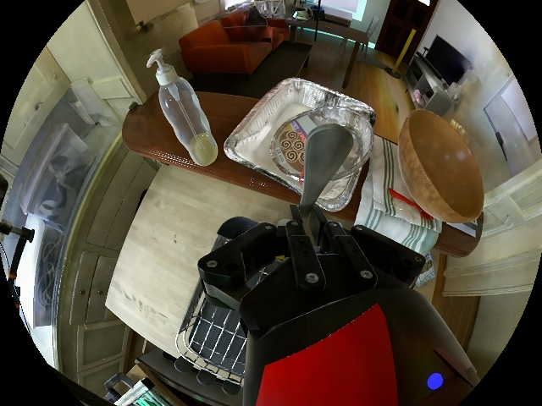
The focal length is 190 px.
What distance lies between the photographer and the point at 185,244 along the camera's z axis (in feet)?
1.646

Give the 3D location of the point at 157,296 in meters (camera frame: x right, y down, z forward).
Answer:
(-0.334, 0.277, 0.444)

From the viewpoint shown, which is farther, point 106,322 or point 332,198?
point 106,322

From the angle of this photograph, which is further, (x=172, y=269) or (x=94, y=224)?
(x=94, y=224)

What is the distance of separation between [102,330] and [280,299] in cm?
150.4

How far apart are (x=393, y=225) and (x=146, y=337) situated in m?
0.748

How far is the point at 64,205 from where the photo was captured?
49.7 centimetres

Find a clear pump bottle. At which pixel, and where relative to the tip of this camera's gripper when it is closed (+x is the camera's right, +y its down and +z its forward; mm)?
(179, 115), offset (-173, -149, 80)

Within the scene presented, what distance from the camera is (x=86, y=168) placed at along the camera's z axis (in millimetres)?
599

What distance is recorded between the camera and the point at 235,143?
0.361 meters

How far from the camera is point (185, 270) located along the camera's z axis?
47.6cm

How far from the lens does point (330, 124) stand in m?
0.087

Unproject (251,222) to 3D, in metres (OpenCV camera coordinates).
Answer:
(-0.039, 0.038, 0.373)

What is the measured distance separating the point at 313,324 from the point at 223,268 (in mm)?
54

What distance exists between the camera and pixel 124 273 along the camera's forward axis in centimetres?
46.1

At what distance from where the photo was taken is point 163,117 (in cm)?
47.3

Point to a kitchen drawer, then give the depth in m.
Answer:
[81,300], 0.540 m

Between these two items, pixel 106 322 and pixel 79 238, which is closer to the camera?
pixel 79 238

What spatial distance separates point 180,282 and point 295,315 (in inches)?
20.31

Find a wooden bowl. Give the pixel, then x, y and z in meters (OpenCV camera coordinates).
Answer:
(456, 189), at (0.491, -0.035, 0.332)
